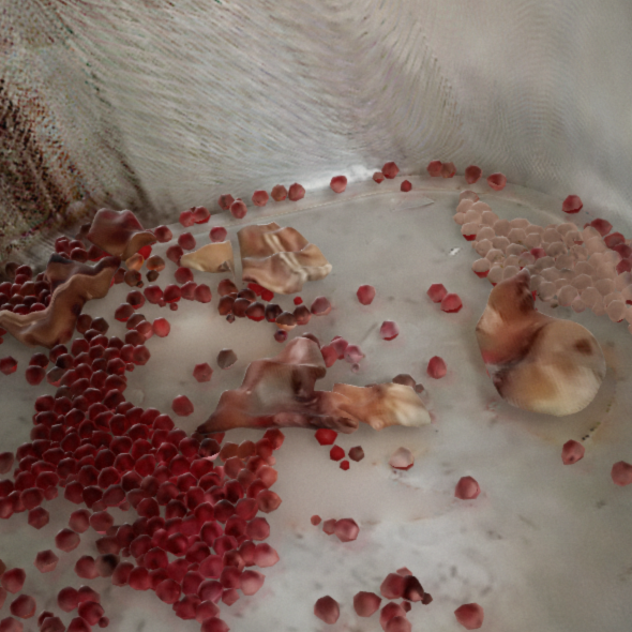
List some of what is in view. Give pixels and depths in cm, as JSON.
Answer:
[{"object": "dried flake", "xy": [271, 260], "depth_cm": 24.9}, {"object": "pod flake", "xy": [389, 401], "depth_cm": 21.0}]

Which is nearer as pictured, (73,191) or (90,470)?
(90,470)

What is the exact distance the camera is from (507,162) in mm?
275

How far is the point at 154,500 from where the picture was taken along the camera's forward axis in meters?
0.208

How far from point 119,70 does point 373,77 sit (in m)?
0.066

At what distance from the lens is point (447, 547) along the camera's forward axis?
194 mm

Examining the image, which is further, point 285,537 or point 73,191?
point 73,191

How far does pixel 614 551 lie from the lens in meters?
0.189

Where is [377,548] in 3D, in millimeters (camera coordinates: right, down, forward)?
(12, 45, 197)

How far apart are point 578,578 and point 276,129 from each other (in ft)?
0.477

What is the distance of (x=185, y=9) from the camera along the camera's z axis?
0.830 feet

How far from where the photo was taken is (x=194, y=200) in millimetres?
284

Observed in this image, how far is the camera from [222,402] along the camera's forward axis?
0.222m

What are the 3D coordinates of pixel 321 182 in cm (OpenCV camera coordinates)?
(0.2, -3.7, 28.5)

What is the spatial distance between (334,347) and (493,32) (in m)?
0.090

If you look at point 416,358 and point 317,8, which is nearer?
point 416,358

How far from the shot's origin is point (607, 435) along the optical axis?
0.681 ft

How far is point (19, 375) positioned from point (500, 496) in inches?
4.66
